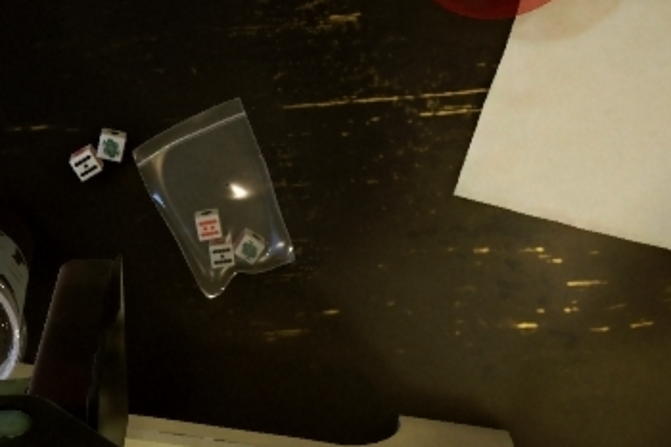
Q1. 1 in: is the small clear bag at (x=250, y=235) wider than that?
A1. yep

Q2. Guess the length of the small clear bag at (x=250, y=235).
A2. That's around 4.3 in.

